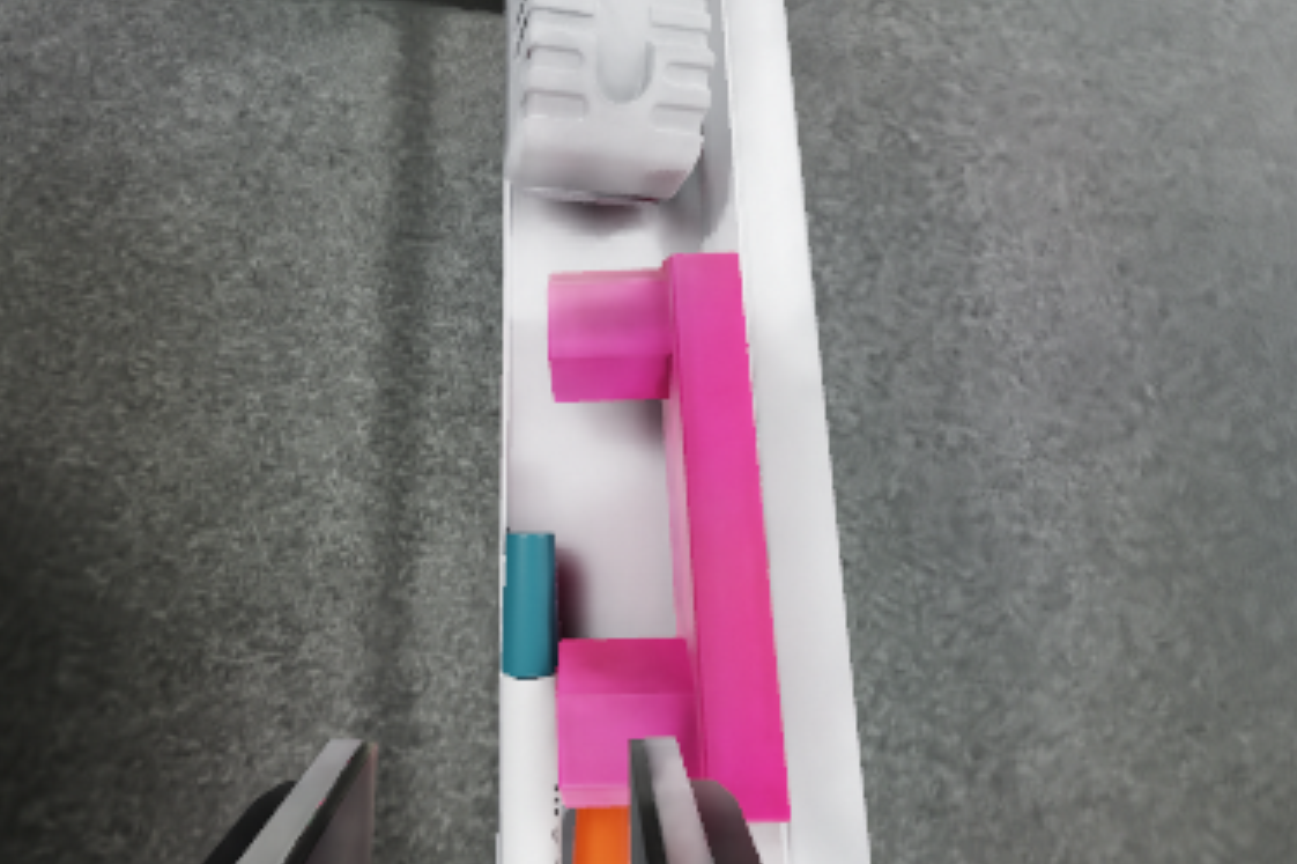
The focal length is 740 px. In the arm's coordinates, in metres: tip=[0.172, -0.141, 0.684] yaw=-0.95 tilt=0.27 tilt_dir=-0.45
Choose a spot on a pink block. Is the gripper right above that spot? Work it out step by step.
Pink block: at (636, 688)
Where the gripper would land: (404, 553)
Offset right in the image: about 0.041 m
Offset up in the image: about 0.003 m
Image right, in the arm's axes = (cos(yaw), sin(yaw)) = (cos(-0.95), sin(-0.95)) = (0.582, -0.813)
Image up, in the arm's axes = (-sin(yaw), cos(yaw)) = (0.813, 0.582)
Move = offset right * image right + offset up * image up = 0.041 * (0.582, -0.813) + 0.003 * (0.813, 0.582) = (0.026, -0.032) m
New position = tip + move = (0.172, -0.141) + (0.026, -0.032) = (0.198, -0.173) m
Distance to move = sqrt(0.026^2 + (-0.032)^2) = 0.041 m
Lined up (within 0.02 m)? 0.041 >= 0.02, so no
